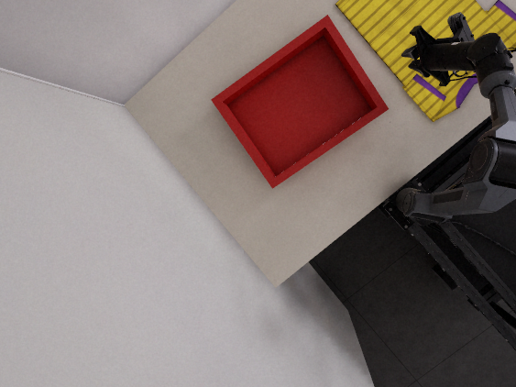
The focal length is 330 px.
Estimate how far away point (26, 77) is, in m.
0.597
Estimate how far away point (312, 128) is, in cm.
92.8
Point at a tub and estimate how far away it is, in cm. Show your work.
Position in the image: (281, 93)
Edges: (241, 143), (358, 61)
Apparent span = sqrt((358 - 241)^2 + (143 - 61)^2) = 143 px
True span: about 37.2 cm
Distance = focal length * true span / apparent span = 330 * 37.2 / 143 = 85.8 cm
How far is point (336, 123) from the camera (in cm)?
92.4
